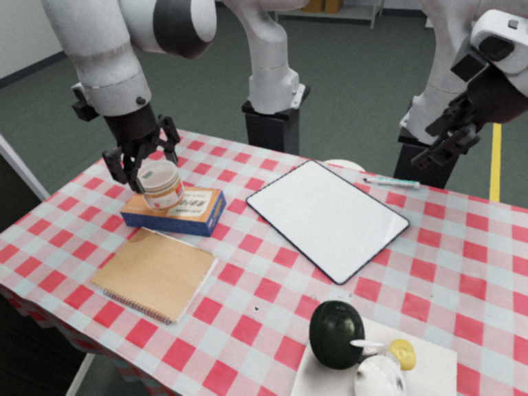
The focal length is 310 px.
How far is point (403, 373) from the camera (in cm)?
42.8
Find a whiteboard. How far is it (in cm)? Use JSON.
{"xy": [357, 237], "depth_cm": 63.5}
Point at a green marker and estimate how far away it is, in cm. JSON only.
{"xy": [390, 182], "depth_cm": 72.9}
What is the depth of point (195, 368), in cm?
48.9
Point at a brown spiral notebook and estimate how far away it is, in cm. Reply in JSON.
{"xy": [163, 262], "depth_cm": 62.1}
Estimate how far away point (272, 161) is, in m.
0.838
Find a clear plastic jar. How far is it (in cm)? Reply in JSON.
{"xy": [164, 199], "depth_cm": 59.2}
